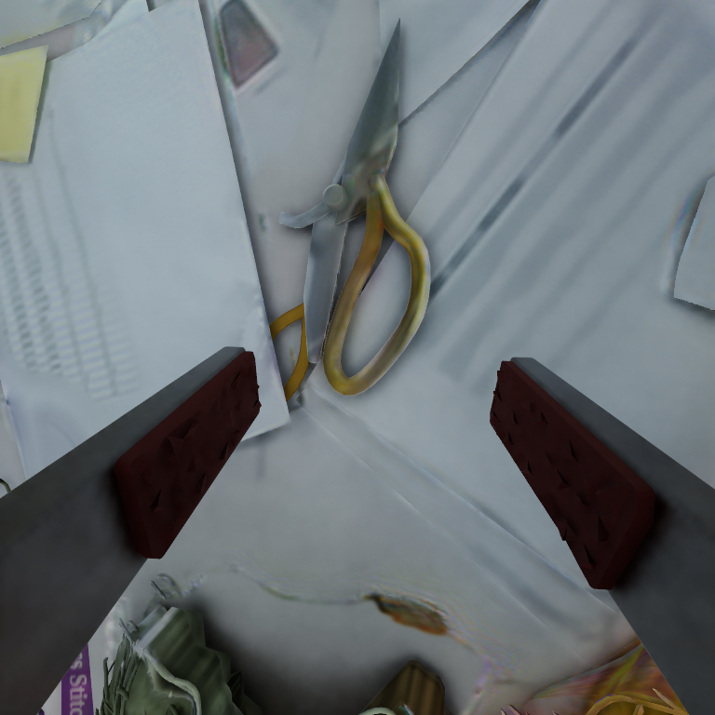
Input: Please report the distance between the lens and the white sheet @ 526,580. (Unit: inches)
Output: The camera is 6.8in from the white sheet @ 526,580.
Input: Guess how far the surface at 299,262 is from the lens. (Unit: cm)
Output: The surface at 299,262 sits about 19.4cm away.
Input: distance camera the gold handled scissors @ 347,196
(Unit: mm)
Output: The camera is 181mm from the gold handled scissors @ 347,196.
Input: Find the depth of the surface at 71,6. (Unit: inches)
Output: Approximately 8.6in.
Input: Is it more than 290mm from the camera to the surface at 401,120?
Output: No
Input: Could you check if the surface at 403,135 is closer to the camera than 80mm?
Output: No
